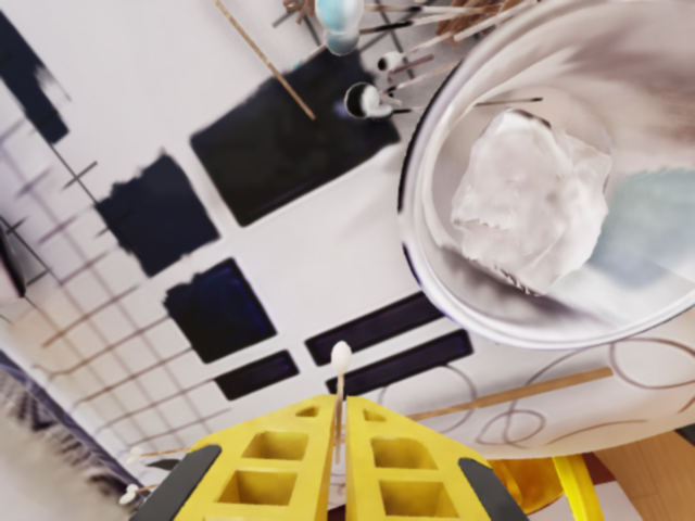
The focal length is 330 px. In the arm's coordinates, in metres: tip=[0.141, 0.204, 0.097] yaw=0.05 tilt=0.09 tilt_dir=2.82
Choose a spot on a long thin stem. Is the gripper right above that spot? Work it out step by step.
Long thin stem: pixel (255, 48)
Spot straight below the gripper: (353, 318)
Error right in the image ≈ -0.035 m
Error up in the image ≈ 0.097 m
Image right, in the arm's axes = (cos(yaw), sin(yaw)) = (cos(0.05), sin(0.05)) = (0.999, 0.050)
Image up, in the arm's axes = (-sin(yaw), cos(yaw)) = (-0.050, 0.999)
Move = error right × image right + error up × image up = -0.035 × (0.999, 0.050) + 0.097 × (-0.050, 0.999) = (-0.040, 0.095) m
Goal = tip + move = (0.141, 0.204) + (-0.040, 0.095) = (0.101, 0.299) m
Length of the move = √((-0.040)² + 0.095²) = 0.103 m
Lined up (within 0.02 m)? 0.103 ≥ 0.02, so no
